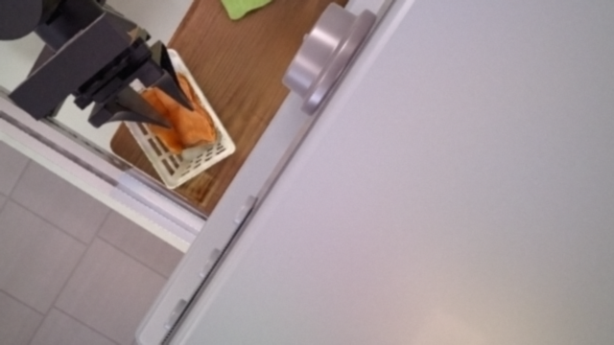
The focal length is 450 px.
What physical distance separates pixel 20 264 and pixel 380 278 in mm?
1743

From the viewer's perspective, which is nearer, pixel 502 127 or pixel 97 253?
pixel 502 127

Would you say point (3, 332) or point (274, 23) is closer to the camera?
point (274, 23)

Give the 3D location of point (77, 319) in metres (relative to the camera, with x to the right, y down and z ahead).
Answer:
(-0.804, 0.515, 1.578)

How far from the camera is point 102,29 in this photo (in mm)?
316

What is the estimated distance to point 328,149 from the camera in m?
0.140

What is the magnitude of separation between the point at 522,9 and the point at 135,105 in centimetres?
39.6

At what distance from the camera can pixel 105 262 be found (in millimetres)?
1546

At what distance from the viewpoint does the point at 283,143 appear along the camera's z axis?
0.774 feet

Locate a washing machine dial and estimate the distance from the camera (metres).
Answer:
(315,59), 0.170 metres

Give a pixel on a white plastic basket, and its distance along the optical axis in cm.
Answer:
(187,156), 61.9 cm

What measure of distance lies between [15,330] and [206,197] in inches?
54.95

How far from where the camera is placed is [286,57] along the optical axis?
0.601 m

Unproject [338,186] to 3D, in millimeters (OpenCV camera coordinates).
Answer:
(10, 4, 142)

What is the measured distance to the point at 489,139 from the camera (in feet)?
0.461

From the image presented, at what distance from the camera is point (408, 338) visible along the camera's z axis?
0.151 m

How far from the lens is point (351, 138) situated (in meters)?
0.140

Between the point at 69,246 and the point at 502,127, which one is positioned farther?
the point at 69,246

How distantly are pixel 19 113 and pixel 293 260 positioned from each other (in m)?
0.568
